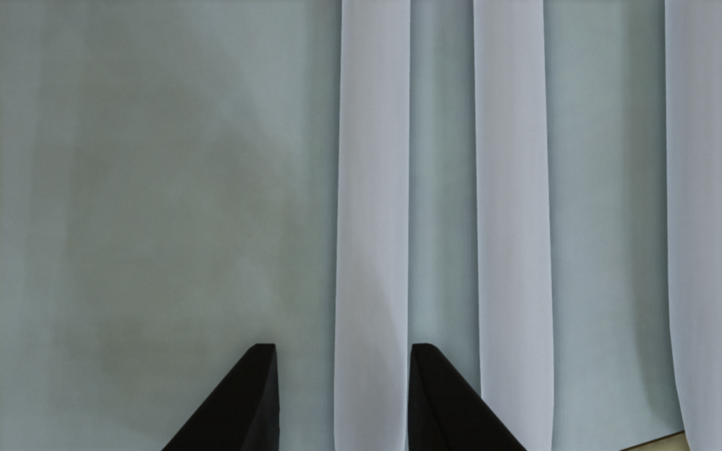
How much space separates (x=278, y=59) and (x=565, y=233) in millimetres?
53

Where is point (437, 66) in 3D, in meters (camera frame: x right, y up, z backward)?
(0.012, 0.026, -0.135)

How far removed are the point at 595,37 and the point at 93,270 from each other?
8.8cm

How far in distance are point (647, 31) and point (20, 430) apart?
11.6cm

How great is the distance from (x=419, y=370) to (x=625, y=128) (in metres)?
0.059

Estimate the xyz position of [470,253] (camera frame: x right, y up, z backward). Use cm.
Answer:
(1.7, -0.4, -13.1)

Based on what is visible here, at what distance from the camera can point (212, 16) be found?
136 mm

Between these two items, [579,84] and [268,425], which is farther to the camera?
[579,84]

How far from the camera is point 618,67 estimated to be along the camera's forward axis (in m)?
0.136

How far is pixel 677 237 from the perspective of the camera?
0.125 meters

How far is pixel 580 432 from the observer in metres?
0.127

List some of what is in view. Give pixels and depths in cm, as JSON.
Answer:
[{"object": "white pen", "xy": [366, 275], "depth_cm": 11.9}]

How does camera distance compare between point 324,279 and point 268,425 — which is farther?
point 324,279

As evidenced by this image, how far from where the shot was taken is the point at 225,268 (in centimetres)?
13.0

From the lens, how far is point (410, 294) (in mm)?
130

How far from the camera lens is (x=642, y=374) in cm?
12.9

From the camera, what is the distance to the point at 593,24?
5.38 inches
